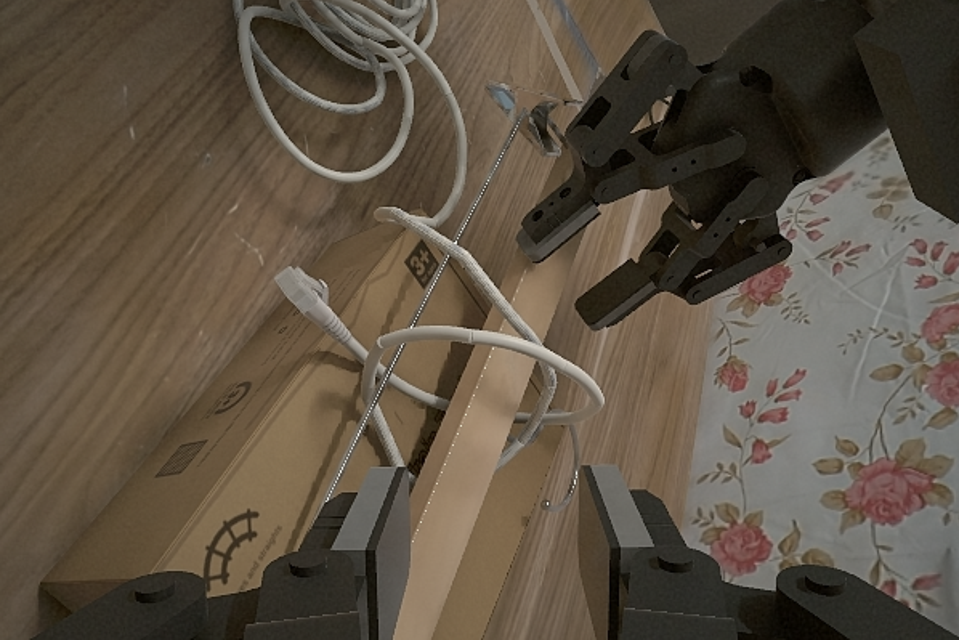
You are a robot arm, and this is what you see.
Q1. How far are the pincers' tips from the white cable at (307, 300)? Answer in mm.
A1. Roughly 145mm

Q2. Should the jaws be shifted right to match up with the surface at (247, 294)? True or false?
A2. False

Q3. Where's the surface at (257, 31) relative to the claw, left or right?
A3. Left

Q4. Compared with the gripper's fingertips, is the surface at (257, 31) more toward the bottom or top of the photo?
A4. Top

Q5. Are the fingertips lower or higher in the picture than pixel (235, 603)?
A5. Higher

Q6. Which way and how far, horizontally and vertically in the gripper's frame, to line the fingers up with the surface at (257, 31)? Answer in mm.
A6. 120mm to the left, then 134mm up

